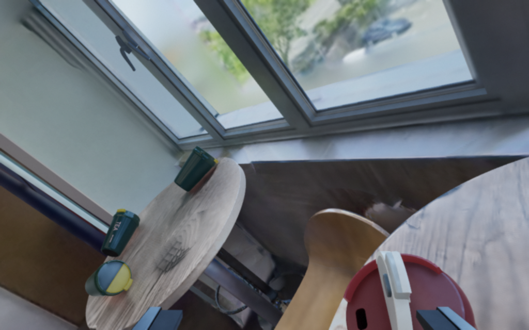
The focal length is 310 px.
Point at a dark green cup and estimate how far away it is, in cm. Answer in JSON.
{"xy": [115, 239], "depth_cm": 99.3}
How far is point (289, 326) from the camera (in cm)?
79.3
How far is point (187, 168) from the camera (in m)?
0.990
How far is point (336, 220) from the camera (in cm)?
72.2
